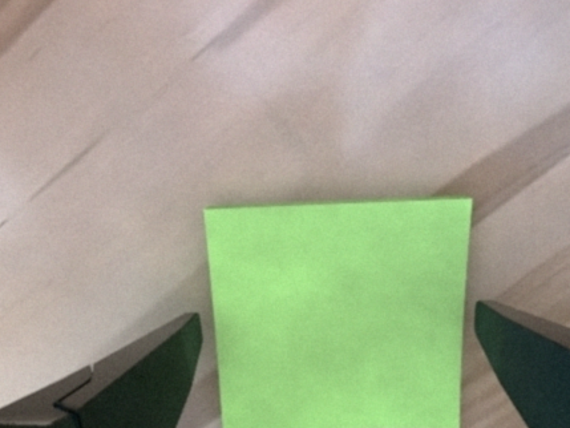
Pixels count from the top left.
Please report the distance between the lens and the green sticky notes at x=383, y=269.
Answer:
0.104 m
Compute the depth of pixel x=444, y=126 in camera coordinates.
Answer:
0.100 m
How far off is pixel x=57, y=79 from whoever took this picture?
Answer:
0.100 m
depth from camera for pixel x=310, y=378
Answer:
0.112 m
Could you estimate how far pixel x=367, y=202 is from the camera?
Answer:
0.100 m
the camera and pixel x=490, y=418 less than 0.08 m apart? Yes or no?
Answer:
No
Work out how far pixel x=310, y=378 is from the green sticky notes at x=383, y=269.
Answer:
0.042 m
